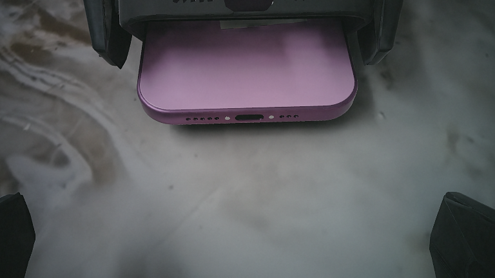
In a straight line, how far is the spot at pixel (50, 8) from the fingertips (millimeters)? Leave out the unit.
135
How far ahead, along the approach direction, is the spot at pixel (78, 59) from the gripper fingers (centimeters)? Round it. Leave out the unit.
8
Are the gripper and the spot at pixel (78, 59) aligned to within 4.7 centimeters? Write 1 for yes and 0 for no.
0
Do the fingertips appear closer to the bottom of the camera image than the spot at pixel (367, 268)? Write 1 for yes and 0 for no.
0
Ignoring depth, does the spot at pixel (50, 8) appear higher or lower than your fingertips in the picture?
higher
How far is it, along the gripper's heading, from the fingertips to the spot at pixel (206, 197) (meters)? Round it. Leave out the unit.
0.03
